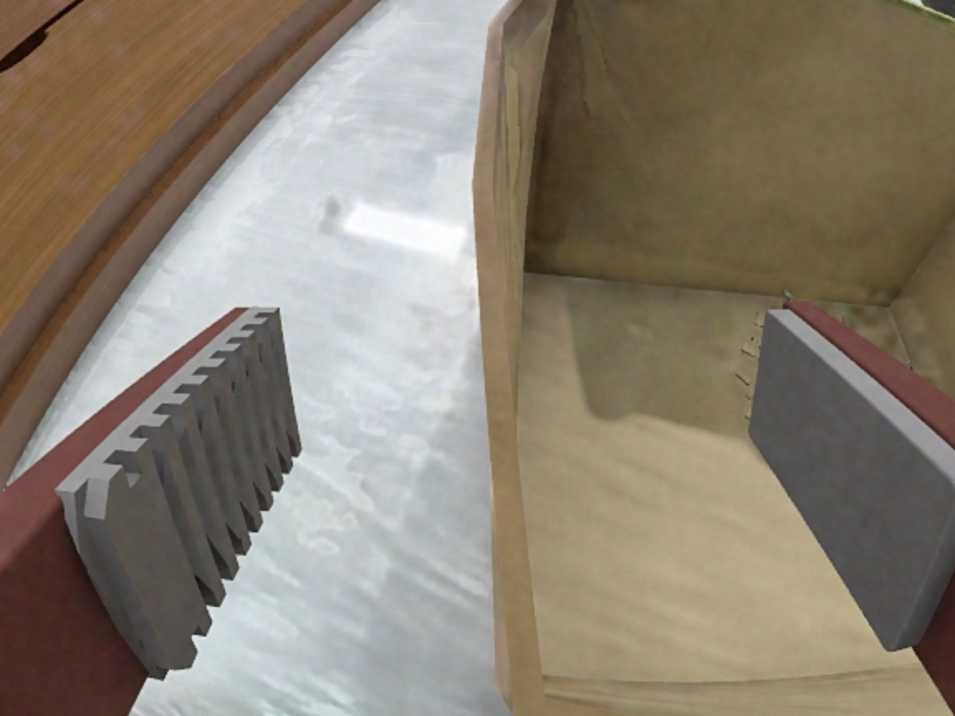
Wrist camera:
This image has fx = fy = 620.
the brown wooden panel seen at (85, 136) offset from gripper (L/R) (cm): left 29
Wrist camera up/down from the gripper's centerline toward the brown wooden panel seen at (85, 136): up
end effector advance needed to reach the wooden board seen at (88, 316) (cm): 21
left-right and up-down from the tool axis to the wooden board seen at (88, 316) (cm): left 24 and down 6
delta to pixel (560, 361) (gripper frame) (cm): right 2, down 8 and forward 20
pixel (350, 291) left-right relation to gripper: left
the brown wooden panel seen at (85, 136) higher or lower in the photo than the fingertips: higher
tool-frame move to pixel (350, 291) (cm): left 9, down 6 and forward 24
